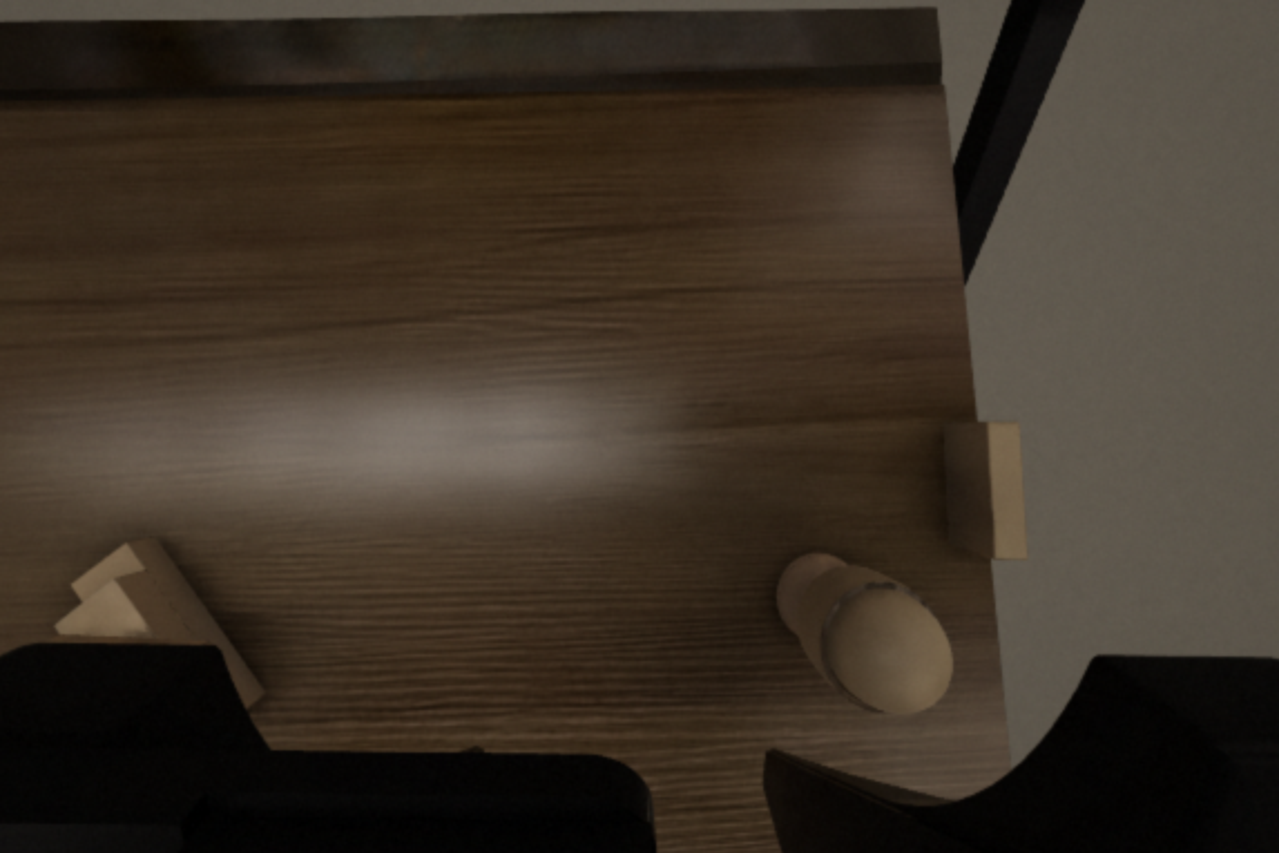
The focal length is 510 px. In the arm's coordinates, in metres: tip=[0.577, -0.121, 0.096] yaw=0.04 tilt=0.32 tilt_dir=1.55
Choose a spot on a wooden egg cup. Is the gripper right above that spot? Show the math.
Wooden egg cup: at (822, 590)
Spot straight below the gripper: (614, 614)
Error right in the picture ≈ 0.080 m
Error up in the picture ≈ 0.026 m
Picture right, in the arm's axes = (cos(yaw), sin(yaw)) = (cos(0.04), sin(0.04)) = (0.999, 0.040)
Picture up, in the arm's axes = (-sin(yaw), cos(yaw)) = (-0.040, 0.999)
Move = error right * picture right + error up * picture up = 0.080 * (0.999, 0.040) + 0.026 * (-0.040, 0.999) = (0.079, 0.029) m
Target = tip + move = (0.577, -0.121) + (0.079, 0.029) = (0.656, -0.092) m
Distance to move = sqrt(0.079^2 + 0.029^2) = 0.084 m
Lined up (within 0.02 m)? 0.084 >= 0.02, so no
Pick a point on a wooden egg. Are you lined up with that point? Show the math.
Wooden egg: at (914, 671)
Spot straight below the gripper: (614, 614)
Error right in the picture ≈ 0.096 m
Error up in the picture ≈ 0.009 m, ignoring height (the point only appears below the landing spot because of the viewpoint)
Picture right, in the arm's axes = (cos(yaw), sin(yaw)) = (cos(0.04), sin(0.04)) = (0.999, 0.040)
Picture up, in the arm's axes = (-sin(yaw), cos(yaw)) = (-0.040, 0.999)
Move = error right * picture right + error up * picture up = 0.096 * (0.999, 0.040) + 0.009 * (-0.040, 0.999) = (0.096, 0.013) m
Target = tip + move = (0.577, -0.121) + (0.096, 0.013) = (0.673, -0.108) m
Distance to move = sqrt(0.096^2 + 0.013^2) = 0.097 m
Lined up (within 0.02 m)? 0.097 >= 0.02, so no
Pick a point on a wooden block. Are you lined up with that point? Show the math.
Wooden block: at (998, 463)
Spot straight below the gripper: (614, 614)
Error right in the picture ≈ 0.168 m
Error up in the picture ≈ 0.075 m
Picture right, in the arm's axes = (cos(yaw), sin(yaw)) = (cos(0.04), sin(0.04)) = (0.999, 0.040)
Picture up, in the arm's axes = (-sin(yaw), cos(yaw)) = (-0.040, 0.999)
Move = error right * picture right + error up * picture up = 0.168 * (0.999, 0.040) + 0.075 * (-0.040, 0.999) = (0.165, 0.082) m
Target = tip + move = (0.577, -0.121) + (0.165, 0.082) = (0.742, -0.039) m
Distance to move = sqrt(0.165^2 + 0.082^2) = 0.184 m
Lined up (within 0.02 m)? 0.184 >= 0.02, so no
